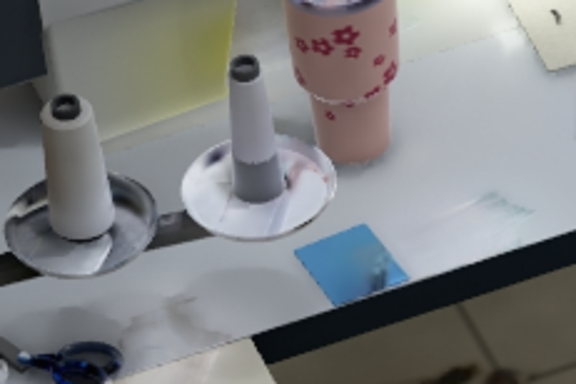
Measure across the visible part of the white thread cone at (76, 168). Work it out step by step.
Real span ≈ 4.5 cm
Endpoints: (45, 172), (104, 165)
Span in the image = √((104 − 45)² + (172 − 165)²) = 59 px
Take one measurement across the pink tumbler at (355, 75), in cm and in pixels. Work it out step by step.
Real span ≈ 8.1 cm
Endpoints: (299, 82), (398, 71)
Span in the image = √((398 − 299)² + (82 − 71)²) = 100 px
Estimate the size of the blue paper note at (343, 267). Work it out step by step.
Real span ≈ 6.6 cm
Endpoints: (314, 279), (388, 250)
Span in the image = √((388 − 314)² + (279 − 250)²) = 79 px
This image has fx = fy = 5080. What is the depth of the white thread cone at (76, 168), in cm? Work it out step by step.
Distance = focal length × real span ÷ span in the image = 5080 × 4.5 ÷ 59 = 387.5 cm
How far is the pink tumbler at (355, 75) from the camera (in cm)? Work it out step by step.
Distance = focal length × real span ÷ span in the image = 5080 × 8.1 ÷ 100 = 411.5 cm
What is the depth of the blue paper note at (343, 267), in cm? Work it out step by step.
Distance = focal length × real span ÷ span in the image = 5080 × 6.6 ÷ 79 = 424.4 cm
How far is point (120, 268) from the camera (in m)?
3.90
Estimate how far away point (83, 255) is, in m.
3.91
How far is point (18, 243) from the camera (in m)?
3.92
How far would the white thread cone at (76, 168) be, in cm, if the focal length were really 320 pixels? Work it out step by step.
Distance = focal length × real span ÷ span in the image = 320 × 4.5 ÷ 59 = 24.4 cm
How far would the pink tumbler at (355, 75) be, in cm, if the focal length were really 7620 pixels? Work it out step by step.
Distance = focal length × real span ÷ span in the image = 7620 × 8.1 ÷ 100 = 617.2 cm
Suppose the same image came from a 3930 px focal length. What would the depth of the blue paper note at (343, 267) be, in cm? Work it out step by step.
Distance = focal length × real span ÷ span in the image = 3930 × 6.6 ÷ 79 = 328.3 cm
